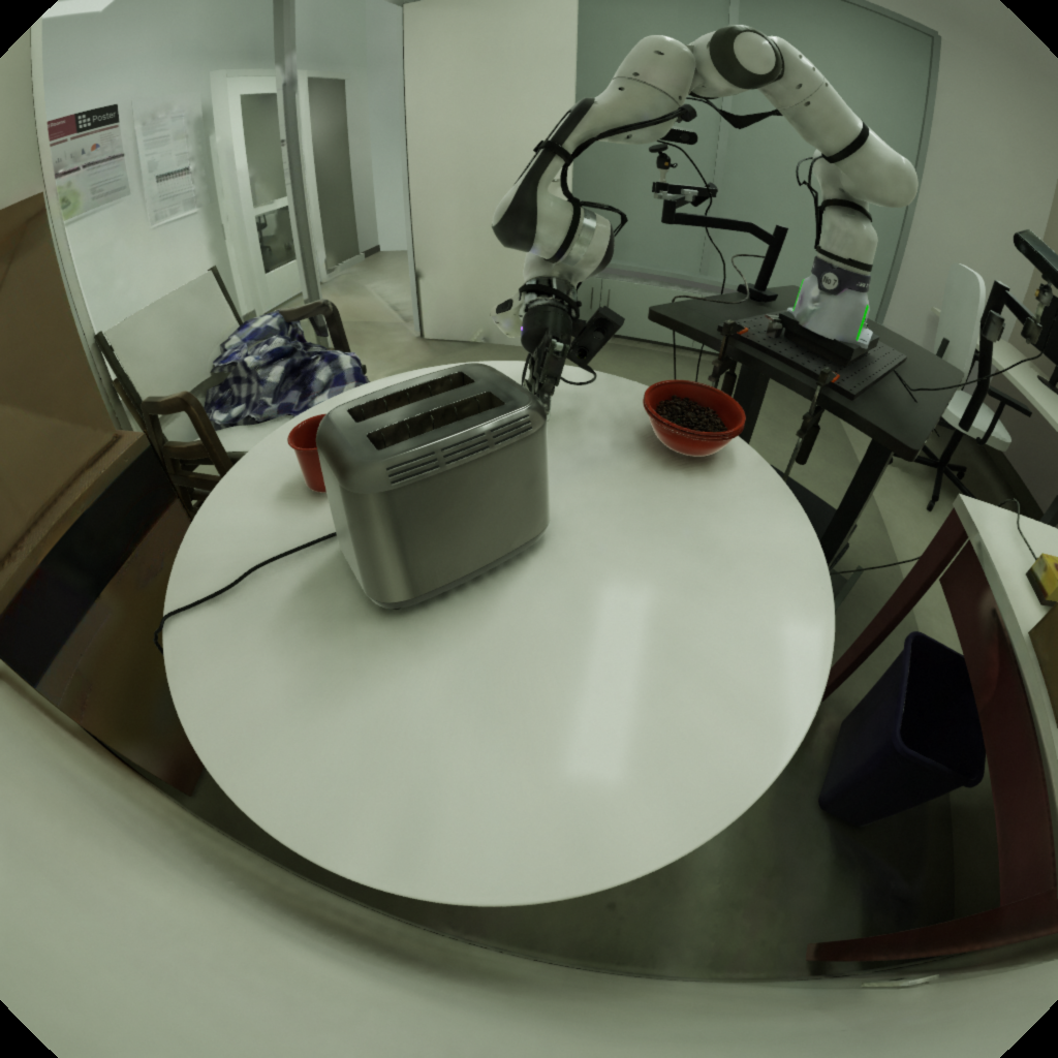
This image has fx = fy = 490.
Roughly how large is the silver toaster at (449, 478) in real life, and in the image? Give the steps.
Physical size ~ 23.1 cm
Edges: (332, 518), (547, 446)
Apparent size = sqrt((547 - 332)**2 + (518 - 446)**2) = 227 px
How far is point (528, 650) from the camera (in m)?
0.486
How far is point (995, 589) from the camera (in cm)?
56.0
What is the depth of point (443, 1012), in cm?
21.4
